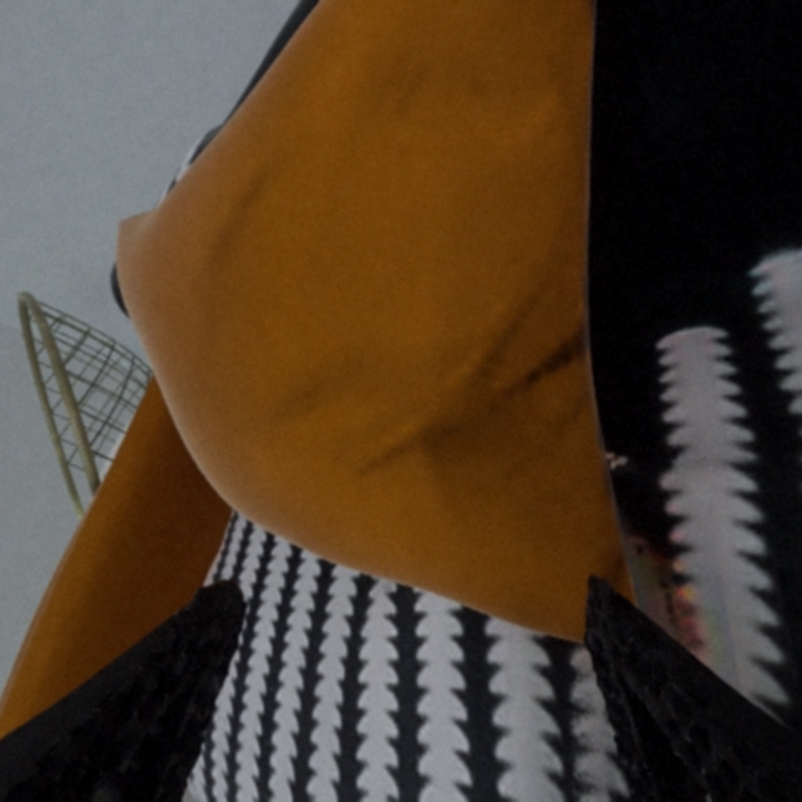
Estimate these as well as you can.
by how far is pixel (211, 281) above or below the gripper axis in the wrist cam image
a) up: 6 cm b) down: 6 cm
a) up: 6 cm
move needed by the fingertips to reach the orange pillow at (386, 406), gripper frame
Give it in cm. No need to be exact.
Left: 2 cm, up: 1 cm, forward: 10 cm.
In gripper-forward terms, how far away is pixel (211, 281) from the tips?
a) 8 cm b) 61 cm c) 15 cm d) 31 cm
c) 15 cm
